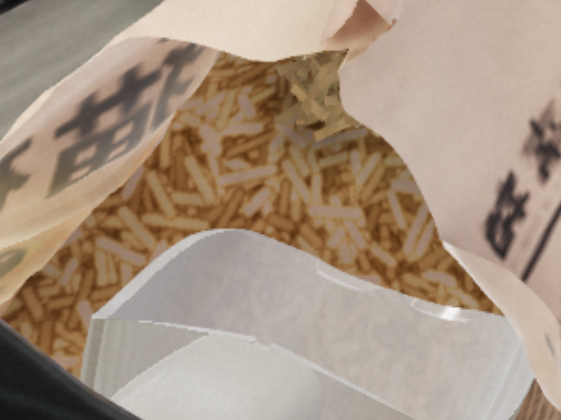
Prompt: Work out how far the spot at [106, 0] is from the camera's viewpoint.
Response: About 844 millimetres.

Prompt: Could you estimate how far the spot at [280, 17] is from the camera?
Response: I'd estimate 567 millimetres.

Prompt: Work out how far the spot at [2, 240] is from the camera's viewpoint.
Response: It's roughly 661 millimetres from the lens.

